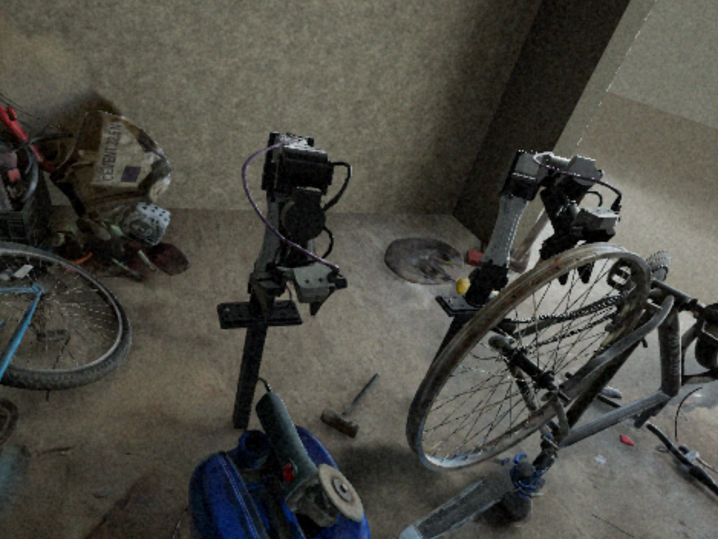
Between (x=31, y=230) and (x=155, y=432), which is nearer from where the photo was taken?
(x=155, y=432)

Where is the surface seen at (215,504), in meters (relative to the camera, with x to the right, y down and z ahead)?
(-0.246, 0.389, 0.723)

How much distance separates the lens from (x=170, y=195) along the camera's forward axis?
2.261 metres

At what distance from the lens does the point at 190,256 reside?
2000 millimetres

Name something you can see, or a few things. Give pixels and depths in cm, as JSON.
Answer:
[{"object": "grey green angle grinder", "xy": [337, 493], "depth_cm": 72.8}]

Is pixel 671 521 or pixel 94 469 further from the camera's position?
pixel 671 521

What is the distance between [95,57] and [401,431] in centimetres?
194.3

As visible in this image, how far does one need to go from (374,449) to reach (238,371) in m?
0.516

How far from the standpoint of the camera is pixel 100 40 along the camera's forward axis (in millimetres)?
1735

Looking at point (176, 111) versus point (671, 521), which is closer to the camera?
point (671, 521)

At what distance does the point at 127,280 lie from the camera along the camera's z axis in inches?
68.61

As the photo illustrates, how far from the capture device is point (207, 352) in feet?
5.120

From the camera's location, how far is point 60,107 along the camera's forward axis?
180.8cm

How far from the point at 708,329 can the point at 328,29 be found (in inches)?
72.18

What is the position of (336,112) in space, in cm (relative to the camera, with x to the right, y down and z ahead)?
(-15.3, -83.5, 238.3)

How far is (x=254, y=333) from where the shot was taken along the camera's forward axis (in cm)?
113.8

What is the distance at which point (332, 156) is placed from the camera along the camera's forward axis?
253.2 cm

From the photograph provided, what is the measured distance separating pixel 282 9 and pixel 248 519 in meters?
2.032
